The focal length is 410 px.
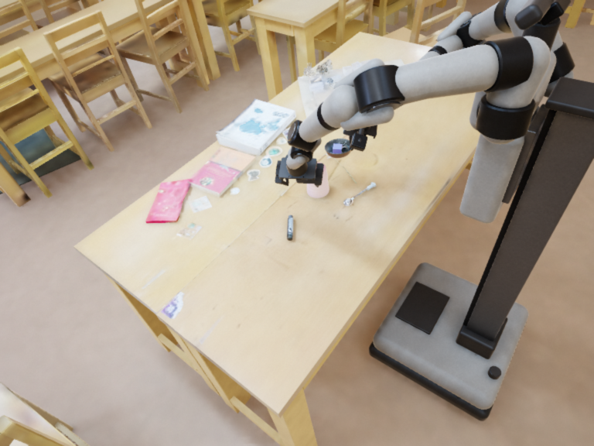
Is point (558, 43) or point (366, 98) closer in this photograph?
point (366, 98)

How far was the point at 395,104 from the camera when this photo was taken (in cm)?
73.2

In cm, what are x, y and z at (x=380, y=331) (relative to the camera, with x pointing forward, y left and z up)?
(164.1, -33.5, -43.4)

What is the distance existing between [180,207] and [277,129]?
0.505m

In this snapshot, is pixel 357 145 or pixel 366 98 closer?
pixel 366 98

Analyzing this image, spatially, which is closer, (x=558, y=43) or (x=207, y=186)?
(x=558, y=43)

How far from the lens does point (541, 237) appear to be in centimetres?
106.1

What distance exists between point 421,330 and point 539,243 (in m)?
0.674

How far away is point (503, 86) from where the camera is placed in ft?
2.381

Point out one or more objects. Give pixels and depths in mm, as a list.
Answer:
- pink pouch [163,202]: 1460 mm
- white book [272,117]: 1708 mm
- pink book [217,166]: 1548 mm

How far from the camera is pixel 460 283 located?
1.745 meters

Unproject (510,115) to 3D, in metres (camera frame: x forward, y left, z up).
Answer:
(0.759, -0.394, 0.198)

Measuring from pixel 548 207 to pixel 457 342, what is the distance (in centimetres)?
75.1

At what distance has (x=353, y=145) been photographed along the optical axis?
1180mm

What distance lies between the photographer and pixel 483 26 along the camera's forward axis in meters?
1.076

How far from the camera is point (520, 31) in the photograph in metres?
0.927

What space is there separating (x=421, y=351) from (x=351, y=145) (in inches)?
34.14

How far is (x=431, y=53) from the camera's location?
1.153 metres
